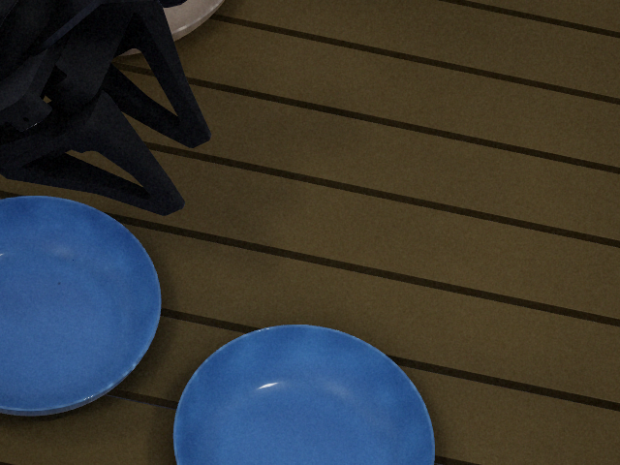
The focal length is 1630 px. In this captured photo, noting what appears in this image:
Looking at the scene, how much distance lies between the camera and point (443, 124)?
3.273 feet

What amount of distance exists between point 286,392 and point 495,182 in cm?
19.8

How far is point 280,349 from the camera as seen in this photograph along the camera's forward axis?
872mm

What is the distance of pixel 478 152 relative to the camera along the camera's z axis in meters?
0.988

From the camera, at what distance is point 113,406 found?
861 mm

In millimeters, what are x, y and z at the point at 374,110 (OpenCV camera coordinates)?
(39, -74, 997)

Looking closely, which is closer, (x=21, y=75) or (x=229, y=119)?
(x=21, y=75)

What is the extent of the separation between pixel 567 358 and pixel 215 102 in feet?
0.858

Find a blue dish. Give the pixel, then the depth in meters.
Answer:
(8,342), 0.873 meters

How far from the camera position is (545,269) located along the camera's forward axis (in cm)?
94.4

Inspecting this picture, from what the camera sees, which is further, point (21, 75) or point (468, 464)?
point (468, 464)

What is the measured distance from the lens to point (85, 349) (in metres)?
0.876

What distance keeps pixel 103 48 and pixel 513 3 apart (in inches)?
17.49

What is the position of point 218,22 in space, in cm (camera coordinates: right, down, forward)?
(-5.7, -13.2, 102.3)

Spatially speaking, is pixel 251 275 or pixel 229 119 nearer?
pixel 251 275

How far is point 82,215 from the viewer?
897mm

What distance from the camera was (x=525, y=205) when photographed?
0.969m

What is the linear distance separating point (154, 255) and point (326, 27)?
207 millimetres
